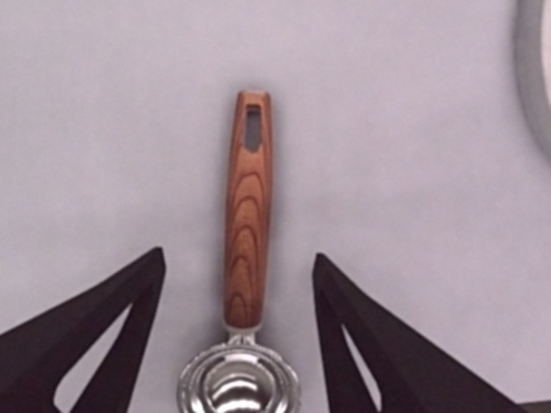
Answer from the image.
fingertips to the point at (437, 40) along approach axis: 2.9 inches.
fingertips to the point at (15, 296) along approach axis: 0.7 inches.
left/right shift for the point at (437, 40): 3.9 inches to the right.
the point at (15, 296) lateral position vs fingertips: 5.3 inches to the left.
